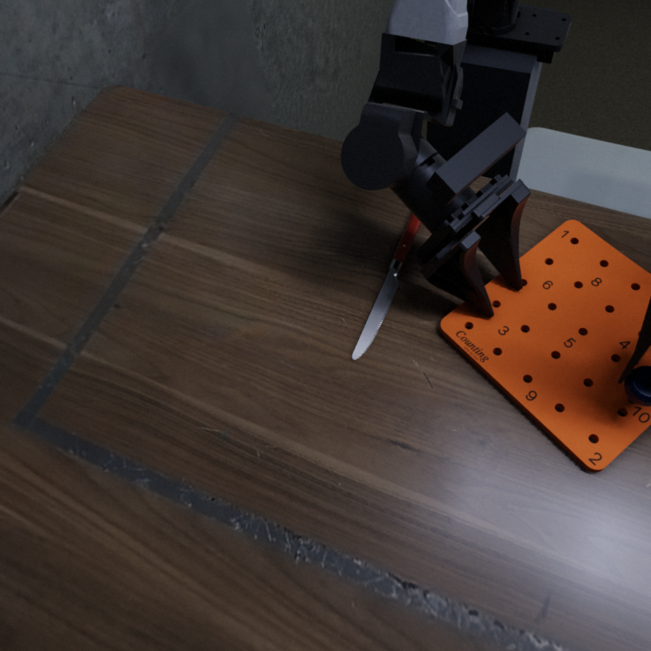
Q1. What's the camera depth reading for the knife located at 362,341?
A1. approximately 64.5 cm

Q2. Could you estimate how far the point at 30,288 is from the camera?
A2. approximately 73.3 cm

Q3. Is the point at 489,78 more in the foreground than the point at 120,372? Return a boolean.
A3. false

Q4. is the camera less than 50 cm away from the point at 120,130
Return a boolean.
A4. false

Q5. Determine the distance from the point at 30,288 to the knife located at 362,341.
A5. approximately 40.8 cm

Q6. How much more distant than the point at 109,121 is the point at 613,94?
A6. approximately 108.0 cm

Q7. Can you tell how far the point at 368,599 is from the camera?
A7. approximately 52.5 cm

